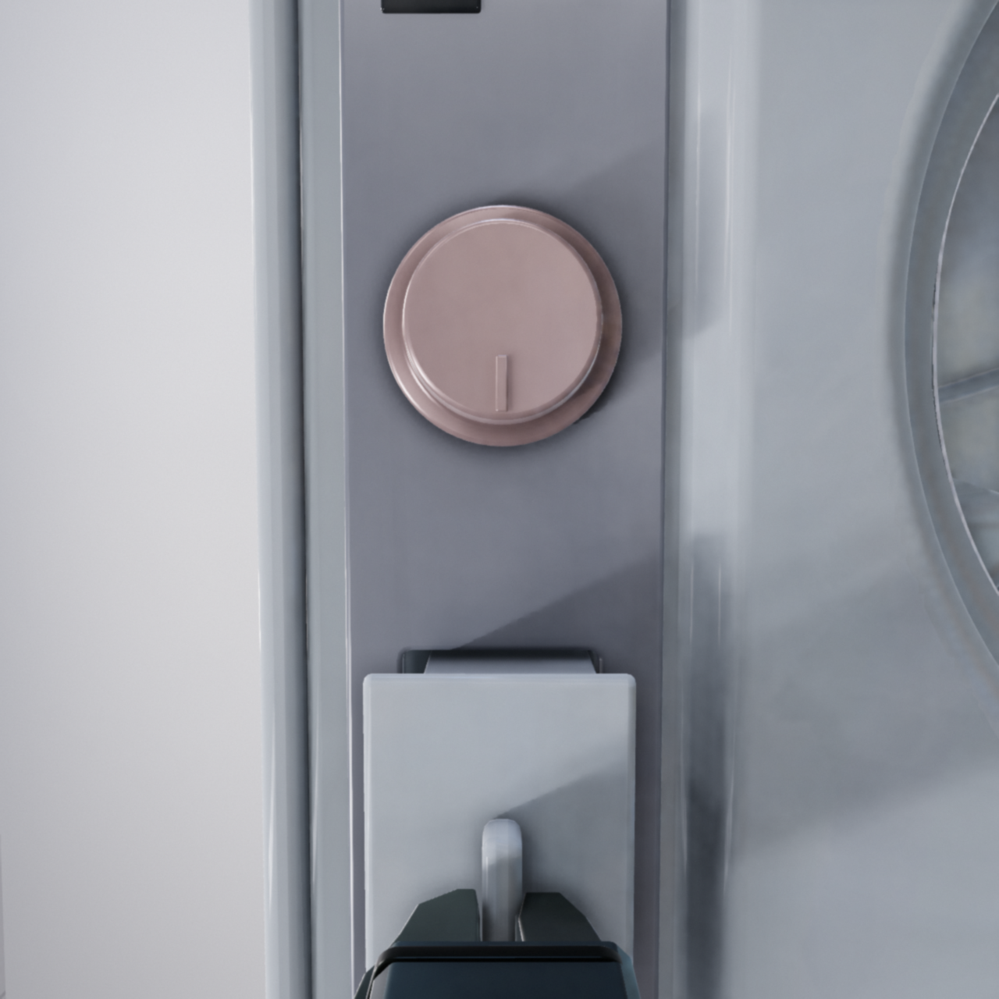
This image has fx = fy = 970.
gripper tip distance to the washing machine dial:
4.1 inches
